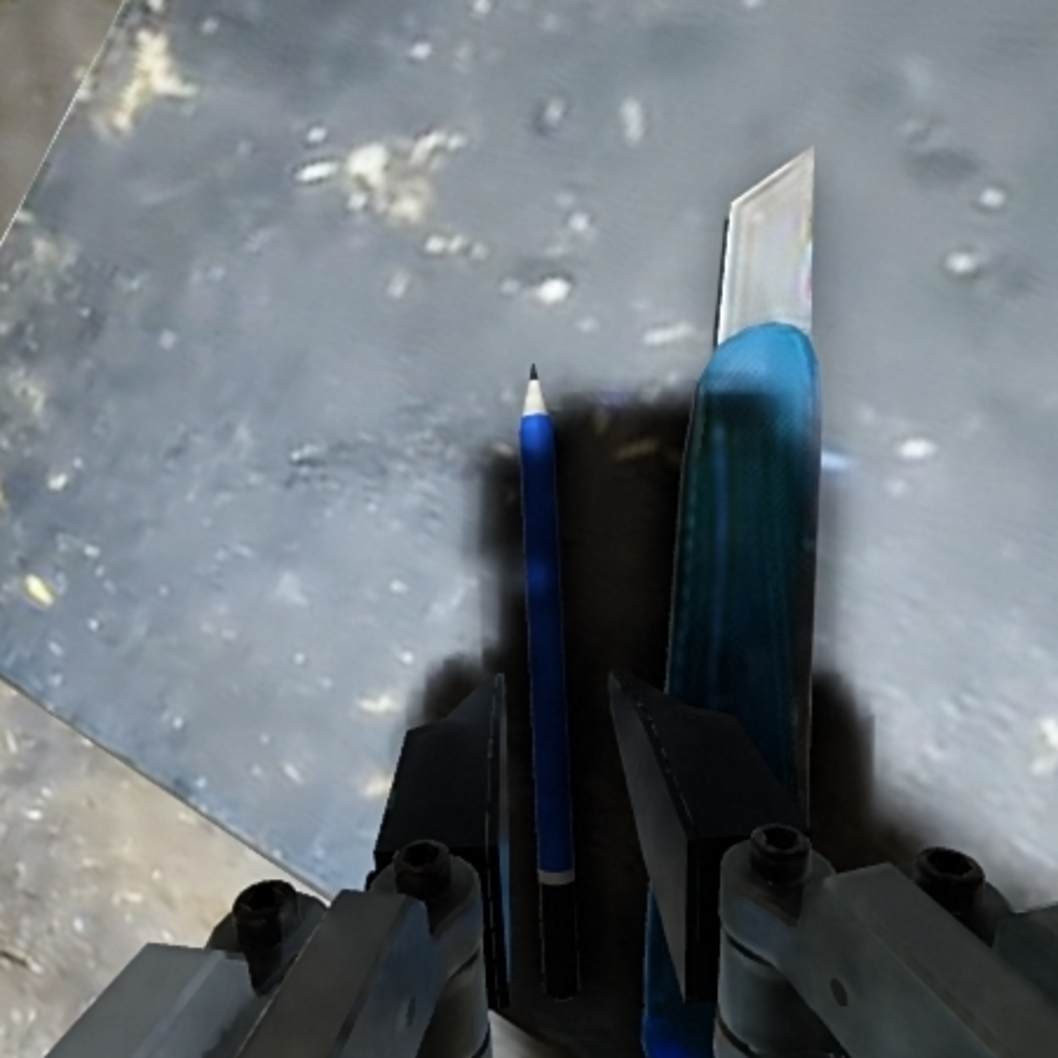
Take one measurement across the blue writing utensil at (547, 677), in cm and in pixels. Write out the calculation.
True size: about 13.3 cm
Edge pixels: (533, 364), (562, 999)
Apparent size = sqrt((562 - 533)^2 + (999 - 364)^2) = 636 px
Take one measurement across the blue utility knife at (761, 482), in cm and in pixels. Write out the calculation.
True size: about 2.6 cm
Edge pixels: (680, 480), (821, 485)
Apparent size = sqrt((821 - 680)^2 + (485 - 480)^2) = 141 px
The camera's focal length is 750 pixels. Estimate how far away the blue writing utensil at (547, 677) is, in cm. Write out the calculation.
Distance = focal length * true size / apparent size = 750 * 13.3 / 636 = 15.7 cm
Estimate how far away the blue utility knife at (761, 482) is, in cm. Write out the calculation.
Distance = focal length * true size / apparent size = 750 * 2.6 / 141 = 13.8 cm
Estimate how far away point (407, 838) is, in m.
0.076
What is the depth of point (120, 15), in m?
0.189
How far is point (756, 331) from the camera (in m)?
0.146
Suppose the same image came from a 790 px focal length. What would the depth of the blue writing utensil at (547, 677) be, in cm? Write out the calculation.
Distance = focal length * true size / apparent size = 790 * 13.3 / 636 = 16.5 cm
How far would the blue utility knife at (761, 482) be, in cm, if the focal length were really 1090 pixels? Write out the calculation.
Distance = focal length * true size / apparent size = 1090 * 2.6 / 141 = 20.1 cm
